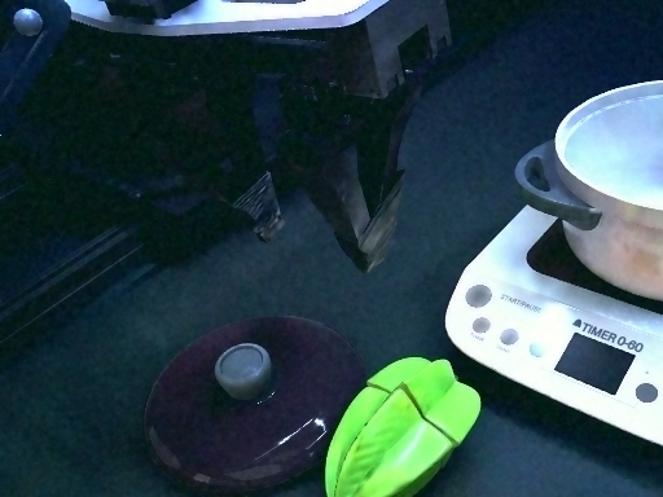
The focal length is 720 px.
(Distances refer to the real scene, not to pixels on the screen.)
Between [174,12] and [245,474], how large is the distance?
198 millimetres

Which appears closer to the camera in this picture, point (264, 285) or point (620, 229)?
point (620, 229)

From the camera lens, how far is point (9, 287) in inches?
18.96

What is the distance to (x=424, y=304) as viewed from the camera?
0.40 metres

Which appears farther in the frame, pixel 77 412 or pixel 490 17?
pixel 490 17

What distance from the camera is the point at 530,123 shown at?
21.02 inches

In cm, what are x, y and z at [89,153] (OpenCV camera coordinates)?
(-17.7, -7.0, 52.9)

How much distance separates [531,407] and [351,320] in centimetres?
11.0

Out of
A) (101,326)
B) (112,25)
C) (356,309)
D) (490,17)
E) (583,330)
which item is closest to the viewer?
(112,25)

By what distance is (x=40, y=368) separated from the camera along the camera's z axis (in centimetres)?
41.1

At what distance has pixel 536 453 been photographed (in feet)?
1.02

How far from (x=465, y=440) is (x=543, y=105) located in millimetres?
317

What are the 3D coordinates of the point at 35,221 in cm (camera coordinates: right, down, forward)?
(-22.3, -2.0, 54.5)

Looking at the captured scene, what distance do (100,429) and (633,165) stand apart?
31.1cm

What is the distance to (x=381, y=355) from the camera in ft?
1.23

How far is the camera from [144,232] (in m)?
0.48

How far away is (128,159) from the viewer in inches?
20.09
